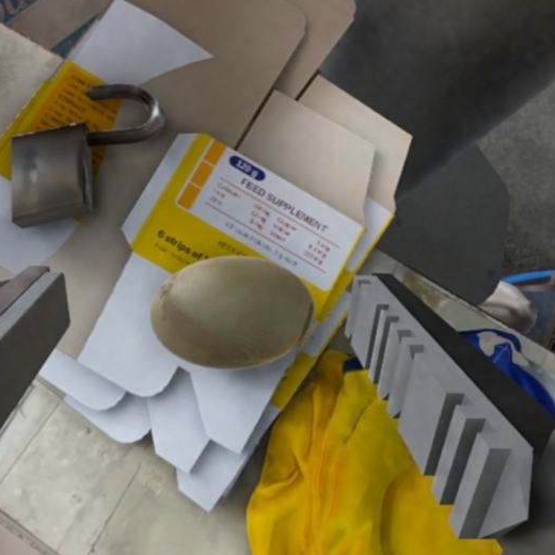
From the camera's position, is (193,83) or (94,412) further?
(193,83)

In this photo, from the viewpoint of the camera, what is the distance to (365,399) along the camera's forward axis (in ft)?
0.74

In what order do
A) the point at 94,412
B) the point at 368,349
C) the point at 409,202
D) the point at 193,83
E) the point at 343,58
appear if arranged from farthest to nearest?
1. the point at 409,202
2. the point at 343,58
3. the point at 193,83
4. the point at 94,412
5. the point at 368,349

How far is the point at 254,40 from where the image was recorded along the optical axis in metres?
0.24

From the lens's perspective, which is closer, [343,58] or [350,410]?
[350,410]

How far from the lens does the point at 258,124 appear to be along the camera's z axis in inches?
9.16

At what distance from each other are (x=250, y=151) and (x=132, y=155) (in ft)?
0.20

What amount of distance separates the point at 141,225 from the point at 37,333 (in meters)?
0.16

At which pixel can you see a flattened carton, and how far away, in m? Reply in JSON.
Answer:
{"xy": [323, 16], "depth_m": 0.257}

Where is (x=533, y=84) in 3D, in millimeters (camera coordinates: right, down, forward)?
(147, -112, 271)

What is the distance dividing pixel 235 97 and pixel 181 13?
0.198 feet

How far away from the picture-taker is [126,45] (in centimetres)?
22.5

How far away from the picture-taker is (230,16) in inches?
9.62

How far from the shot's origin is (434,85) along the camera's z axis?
10.77 inches

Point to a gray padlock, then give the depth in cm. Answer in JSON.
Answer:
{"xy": [47, 184], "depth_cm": 19.4}

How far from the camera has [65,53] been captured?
29.07 inches

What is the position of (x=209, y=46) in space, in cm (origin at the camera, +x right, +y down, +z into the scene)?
(-3.9, -12.9, 23.8)

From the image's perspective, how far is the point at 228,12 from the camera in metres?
0.24

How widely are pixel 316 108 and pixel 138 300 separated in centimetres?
14.5
